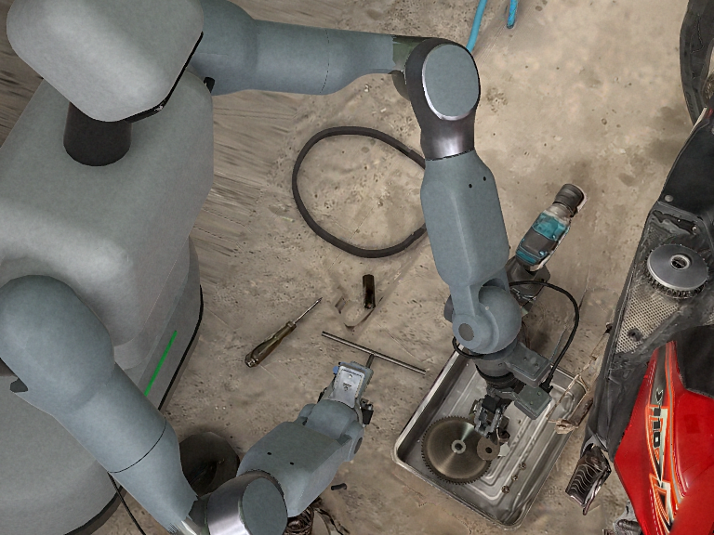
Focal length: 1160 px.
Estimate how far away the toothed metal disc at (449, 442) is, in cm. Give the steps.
True size ≈ 12.1 cm
Opposite edges: (438, 420), (469, 482)
Size in the image = √((469 − 438)² + (482 − 420)²) = 69 px
Distance from the camera = focal length × true size / size in the image = 1160 × 12.1 / 69 = 203.4 cm
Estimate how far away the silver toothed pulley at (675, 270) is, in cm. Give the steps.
True size ≈ 10.3 cm
Opposite edges: (644, 260), (707, 281)
Size in the image = √((707 − 644)² + (281 − 260)²) = 66 px
Distance from the camera = focal length × true size / size in the image = 1160 × 10.3 / 66 = 181.0 cm
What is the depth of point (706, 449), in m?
1.321
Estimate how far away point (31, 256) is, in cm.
122.9
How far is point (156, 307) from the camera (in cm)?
151.1
